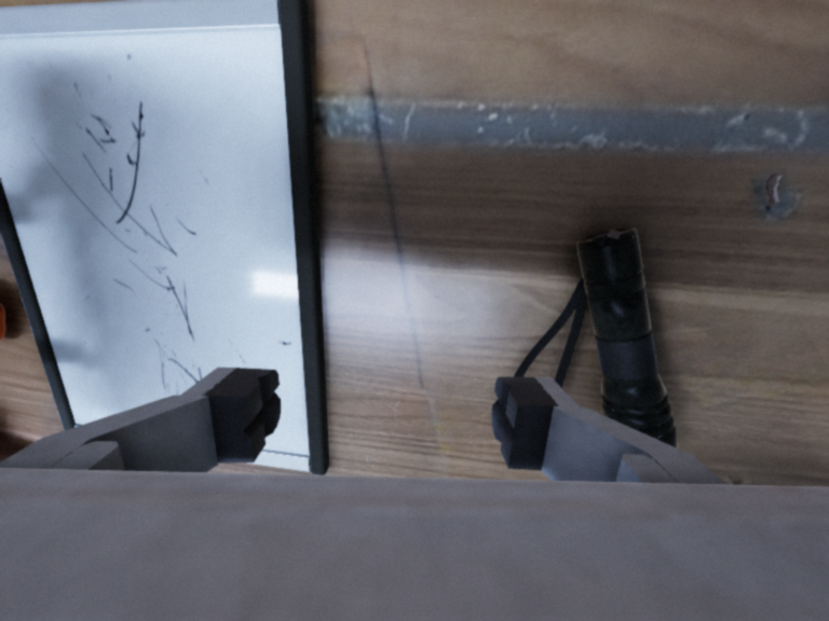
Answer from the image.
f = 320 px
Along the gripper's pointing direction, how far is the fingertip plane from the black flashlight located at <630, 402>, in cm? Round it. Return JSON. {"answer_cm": 6}
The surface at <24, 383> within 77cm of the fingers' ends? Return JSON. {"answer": true}
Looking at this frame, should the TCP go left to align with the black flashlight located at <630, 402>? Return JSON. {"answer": false}
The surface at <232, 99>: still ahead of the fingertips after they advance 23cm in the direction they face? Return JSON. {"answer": false}
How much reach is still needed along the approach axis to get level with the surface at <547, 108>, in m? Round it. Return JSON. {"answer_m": 0.09}
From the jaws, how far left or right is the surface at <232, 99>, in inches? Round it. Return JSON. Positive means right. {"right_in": -3}
